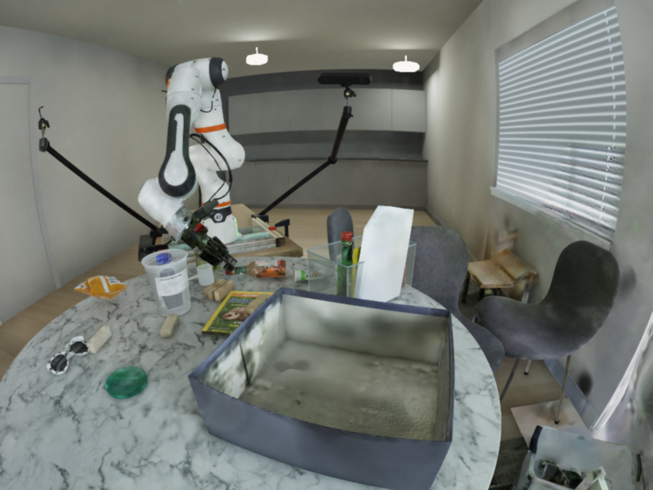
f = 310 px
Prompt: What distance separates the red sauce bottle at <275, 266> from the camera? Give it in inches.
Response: 34.3 inches

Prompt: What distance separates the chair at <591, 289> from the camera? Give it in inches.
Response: 36.9 inches

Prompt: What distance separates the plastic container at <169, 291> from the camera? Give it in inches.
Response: 25.4 inches

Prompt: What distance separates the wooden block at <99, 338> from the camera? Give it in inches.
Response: 20.5 inches

